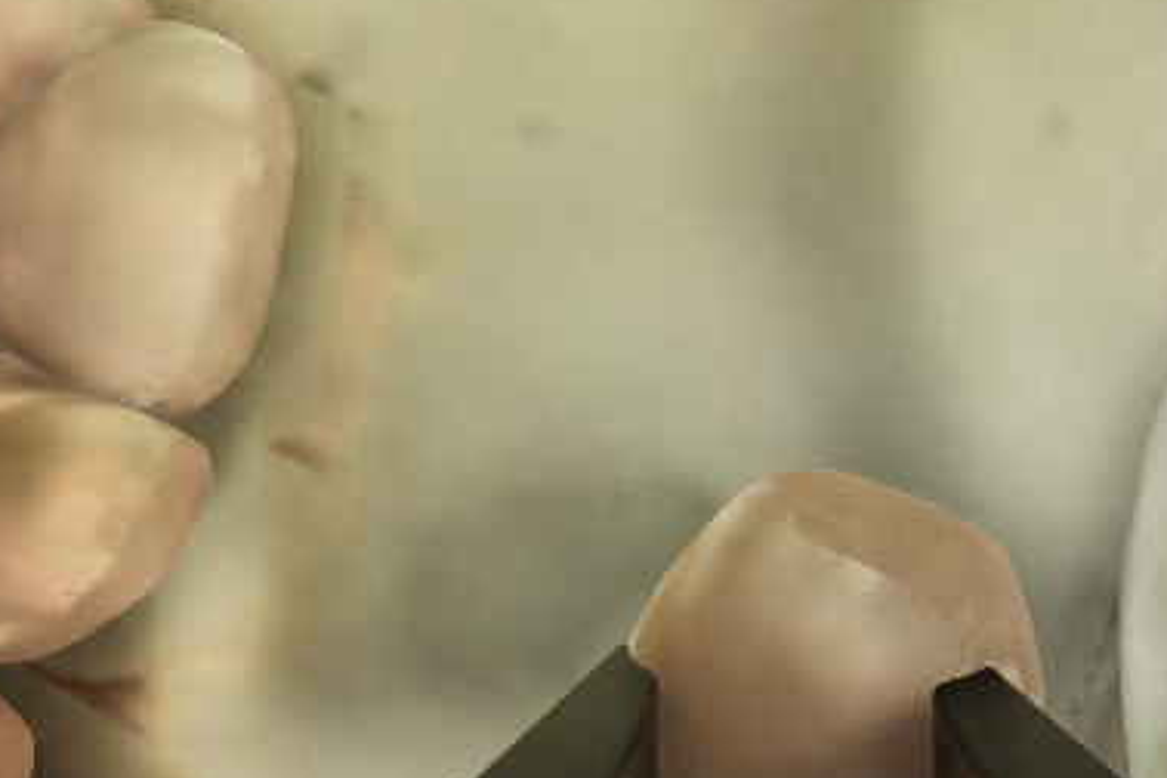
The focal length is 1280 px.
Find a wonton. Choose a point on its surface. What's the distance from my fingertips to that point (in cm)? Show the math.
Where the fingertips would meet: at (787, 699), depth ≈ 11.2 cm
Wonton: at (103, 251), depth ≈ 12.1 cm
Forward = object depth - fingertip depth = 12.1 - 11.2 = 0.9 cm
Right of the fingertips ≈ -6.4 cm
Down from the fingertips ≈ -3.9 cm
Total distance = √(forward² + right² + down²) = √(0.9² + (-6.4)² + (-3.9)²) = 7.5 cm
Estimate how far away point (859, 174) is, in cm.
15.7
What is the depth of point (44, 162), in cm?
12.1
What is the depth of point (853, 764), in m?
0.097
